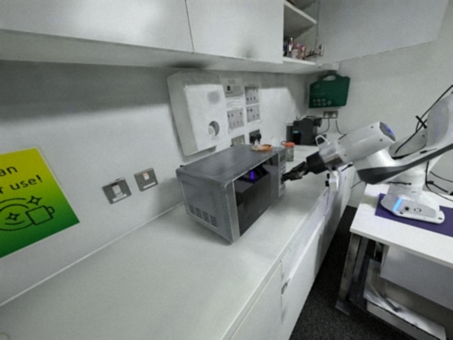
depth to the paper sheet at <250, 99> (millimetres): 1186
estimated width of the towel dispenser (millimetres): 266
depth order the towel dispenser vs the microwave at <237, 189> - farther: towel dispenser
